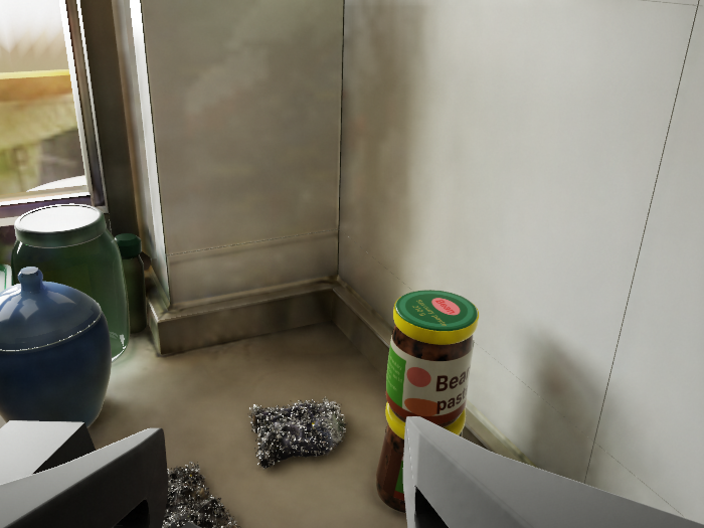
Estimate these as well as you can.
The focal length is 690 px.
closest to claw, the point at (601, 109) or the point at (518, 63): The point at (601, 109).
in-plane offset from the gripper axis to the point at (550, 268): Right: 18 centimeters / down: 8 centimeters.
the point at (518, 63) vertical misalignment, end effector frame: Up: 6 centimeters.
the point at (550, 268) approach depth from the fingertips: 37 centimeters.
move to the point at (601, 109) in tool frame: Right: 18 centimeters / up: 3 centimeters / forward: 34 centimeters.
